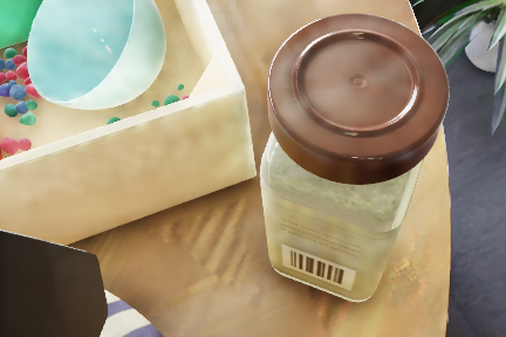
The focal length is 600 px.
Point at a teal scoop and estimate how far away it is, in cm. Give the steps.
Pixel: (96, 68)
Opposite edges: (27, 54), (165, 54)
Span in pixels = 165 − 27 = 138 px
True span ≈ 5.9 cm
Distance = focal length × true span ÷ span in pixels = 600 × 5.9 ÷ 138 = 25.7 cm
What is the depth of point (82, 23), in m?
0.264
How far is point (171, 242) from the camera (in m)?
0.240
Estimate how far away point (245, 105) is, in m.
0.205
